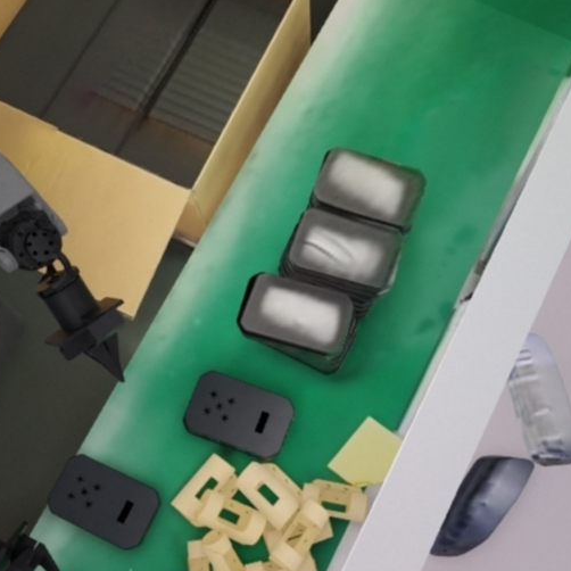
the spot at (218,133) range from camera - 4.8 feet.
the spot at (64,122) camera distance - 4.8 feet.
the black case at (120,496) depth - 4.4 feet.
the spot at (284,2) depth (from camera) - 5.0 feet.
